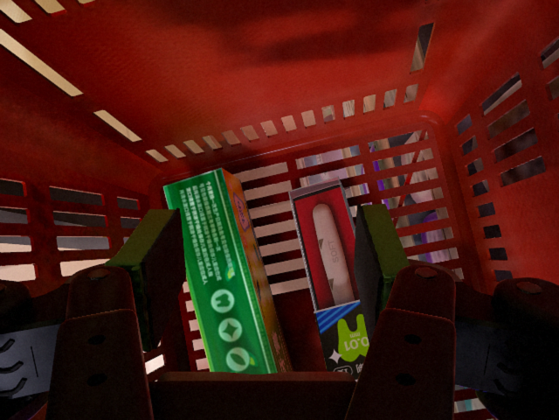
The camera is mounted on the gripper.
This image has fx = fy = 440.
Question: State the lateral offset of point (85, 53) with respect to the gripper tips. In millimeters, please.
Answer: Left 83 millimeters

Question: State the lateral offset of point (452, 18) with respect to the gripper tips. In millimeters, please.
Answer: Right 90 millimeters

Question: State the lateral offset of point (300, 334) with respect to the gripper tips. In millimeters, please.
Answer: Right 20 millimeters

Question: Measure how far point (85, 53) sits above or below the gripper's centerline in the wrist view. In millimeters, please.
Answer: Up 57 millimeters

Question: Which direction along the image's vertical axis must the gripper shift to point at point (300, 334)?
Answer: Down

Question: How far into the scene is point (300, 334), counting from the camera? In millimeters, please.
Answer: 331 millimeters

